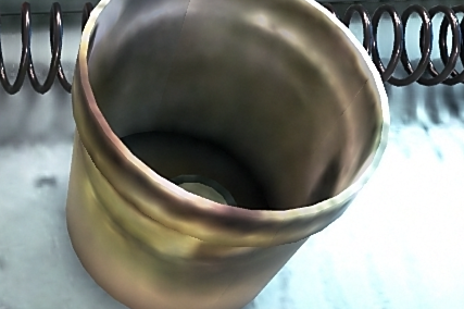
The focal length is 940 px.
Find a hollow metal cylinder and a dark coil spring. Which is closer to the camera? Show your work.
Hollow metal cylinder: at (271, 66), depth ≈ 31.8 cm
Dark coil spring: at (455, 52), depth ≈ 37.6 cm
Depths: 31.8 < 37.6
Answer: hollow metal cylinder
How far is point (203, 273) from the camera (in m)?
0.275
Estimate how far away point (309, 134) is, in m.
0.315
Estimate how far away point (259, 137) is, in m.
0.338
